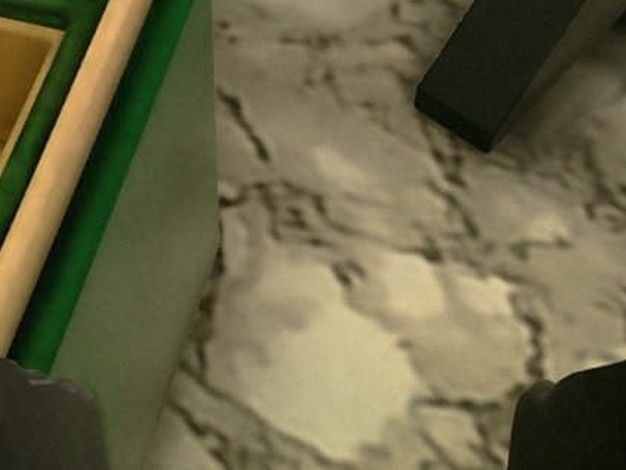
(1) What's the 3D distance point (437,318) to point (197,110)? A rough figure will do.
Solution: 2 inches
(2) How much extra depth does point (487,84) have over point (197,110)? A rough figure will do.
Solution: 2 inches
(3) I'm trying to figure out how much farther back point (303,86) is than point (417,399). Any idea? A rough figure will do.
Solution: 1 inch
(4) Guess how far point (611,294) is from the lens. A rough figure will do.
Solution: 7 inches
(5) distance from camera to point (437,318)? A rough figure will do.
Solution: 7 inches
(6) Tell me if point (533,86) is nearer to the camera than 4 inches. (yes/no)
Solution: no
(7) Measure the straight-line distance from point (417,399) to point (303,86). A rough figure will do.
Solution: 2 inches
